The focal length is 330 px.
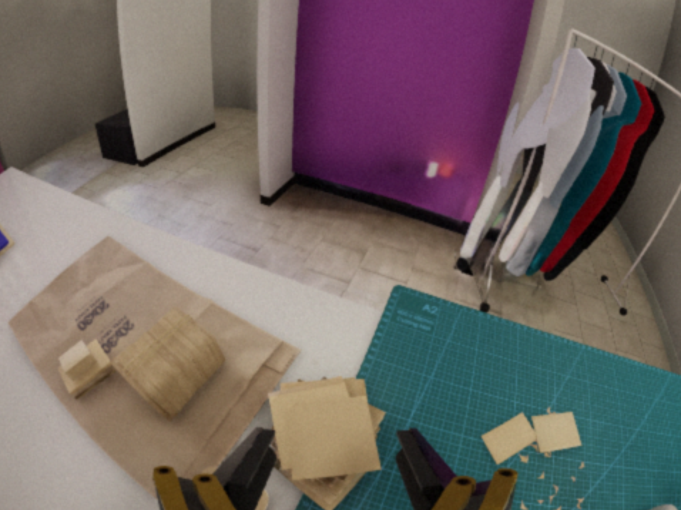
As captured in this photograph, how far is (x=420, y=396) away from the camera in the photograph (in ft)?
0.918

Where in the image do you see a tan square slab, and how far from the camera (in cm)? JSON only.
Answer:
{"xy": [339, 381], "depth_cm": 24.8}

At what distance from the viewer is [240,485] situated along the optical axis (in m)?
0.108

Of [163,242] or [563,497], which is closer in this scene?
[563,497]

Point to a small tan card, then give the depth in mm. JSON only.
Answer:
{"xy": [515, 436], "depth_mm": 245}

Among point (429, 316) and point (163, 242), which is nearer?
point (429, 316)

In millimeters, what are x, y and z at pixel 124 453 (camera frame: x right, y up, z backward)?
(-181, -166, -203)

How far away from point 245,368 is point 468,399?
8.27 inches

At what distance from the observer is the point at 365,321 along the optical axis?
0.347m

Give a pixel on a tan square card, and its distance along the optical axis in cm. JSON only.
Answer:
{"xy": [349, 439], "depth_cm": 20.7}

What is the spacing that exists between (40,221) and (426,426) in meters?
0.668

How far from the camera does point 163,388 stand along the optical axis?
214 millimetres

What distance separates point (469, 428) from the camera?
256mm

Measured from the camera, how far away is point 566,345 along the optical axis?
0.329 metres

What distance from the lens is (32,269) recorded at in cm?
34.1

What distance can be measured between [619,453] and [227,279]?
0.486 metres

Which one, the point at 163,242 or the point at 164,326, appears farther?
the point at 163,242

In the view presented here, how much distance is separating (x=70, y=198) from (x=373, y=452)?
0.652 metres

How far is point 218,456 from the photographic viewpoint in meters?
0.221

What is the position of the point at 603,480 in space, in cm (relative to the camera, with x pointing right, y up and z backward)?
(25.7, -21.9, -19.9)
